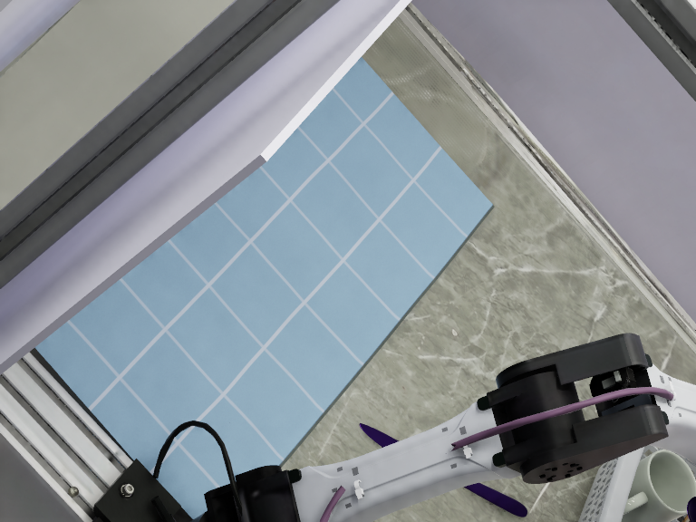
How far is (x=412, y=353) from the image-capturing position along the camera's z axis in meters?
2.480

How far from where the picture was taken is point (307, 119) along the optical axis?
253.6 centimetres

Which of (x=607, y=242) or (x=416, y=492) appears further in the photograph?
(x=607, y=242)

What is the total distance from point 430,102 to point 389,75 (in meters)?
0.058

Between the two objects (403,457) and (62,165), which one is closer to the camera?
(62,165)

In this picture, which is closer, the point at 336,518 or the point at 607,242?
the point at 336,518

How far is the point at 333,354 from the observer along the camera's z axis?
94.83 inches

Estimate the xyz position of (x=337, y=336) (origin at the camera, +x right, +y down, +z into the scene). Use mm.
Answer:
(-10, 76, 2423)

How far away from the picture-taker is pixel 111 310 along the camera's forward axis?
7.407 feet

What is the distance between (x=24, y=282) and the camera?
1923 millimetres

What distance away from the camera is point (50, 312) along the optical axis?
145.1cm

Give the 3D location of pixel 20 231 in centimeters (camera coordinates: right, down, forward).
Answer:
(-22.1, -2.0, 162.3)

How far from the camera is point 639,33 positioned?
1295mm

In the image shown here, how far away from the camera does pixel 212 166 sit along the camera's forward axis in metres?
1.412

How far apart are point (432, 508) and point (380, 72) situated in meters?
0.517

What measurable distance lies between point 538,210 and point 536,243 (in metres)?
0.046

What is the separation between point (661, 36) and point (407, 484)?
0.811m
